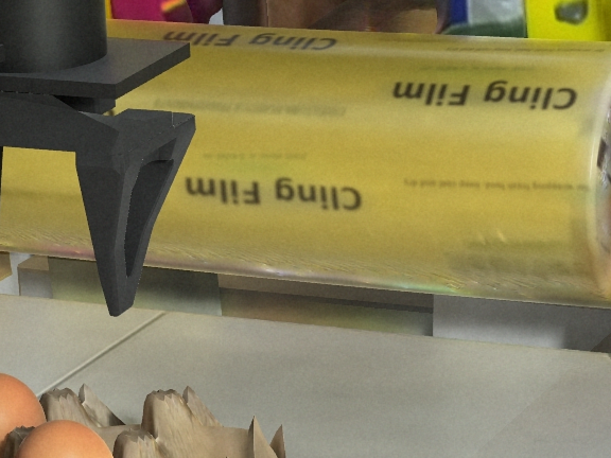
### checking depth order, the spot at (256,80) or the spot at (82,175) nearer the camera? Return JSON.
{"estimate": "spot at (82,175)"}

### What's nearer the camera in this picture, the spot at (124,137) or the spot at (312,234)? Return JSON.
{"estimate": "spot at (124,137)"}

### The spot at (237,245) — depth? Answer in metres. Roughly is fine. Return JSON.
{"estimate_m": 1.5}

